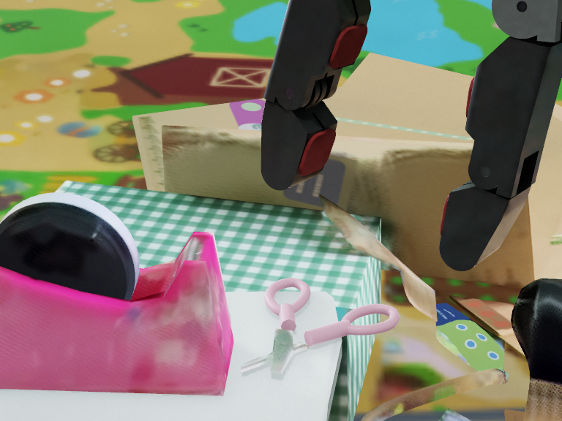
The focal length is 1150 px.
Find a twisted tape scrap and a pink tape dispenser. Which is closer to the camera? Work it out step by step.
Twisted tape scrap: at (354, 239), depth ≈ 103.0 cm
Pink tape dispenser: at (109, 337), depth ≈ 65.8 cm
Comparison: 65.8 < 103.0
Closer: pink tape dispenser
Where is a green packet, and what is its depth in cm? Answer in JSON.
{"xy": [486, 349], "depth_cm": 108.4}
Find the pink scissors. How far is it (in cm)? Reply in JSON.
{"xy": [284, 354], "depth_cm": 69.6}
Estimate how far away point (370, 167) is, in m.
1.056
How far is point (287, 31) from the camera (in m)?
0.700
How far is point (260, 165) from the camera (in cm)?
109.7
